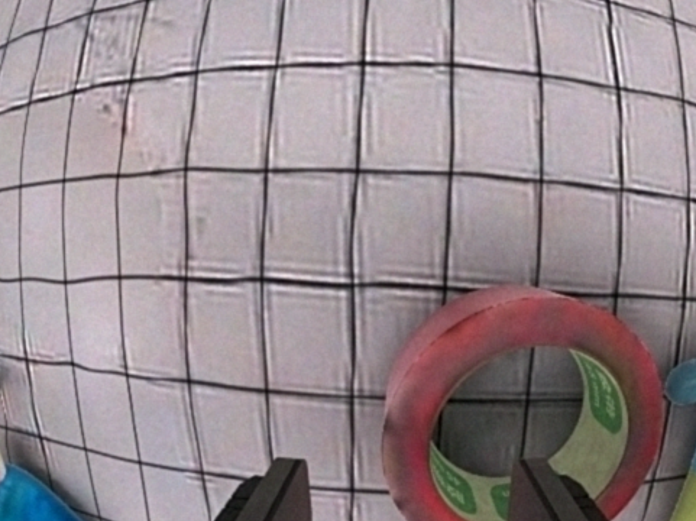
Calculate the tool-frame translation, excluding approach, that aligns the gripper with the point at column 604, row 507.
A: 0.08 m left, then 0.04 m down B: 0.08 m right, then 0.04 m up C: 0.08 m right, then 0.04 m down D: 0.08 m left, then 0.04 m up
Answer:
C
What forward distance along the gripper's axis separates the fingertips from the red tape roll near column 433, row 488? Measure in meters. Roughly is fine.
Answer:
0.05 m
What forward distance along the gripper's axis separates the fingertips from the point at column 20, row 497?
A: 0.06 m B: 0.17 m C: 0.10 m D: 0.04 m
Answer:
A
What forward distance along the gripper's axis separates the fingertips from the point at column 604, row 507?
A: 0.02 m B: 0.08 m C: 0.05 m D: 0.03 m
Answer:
C
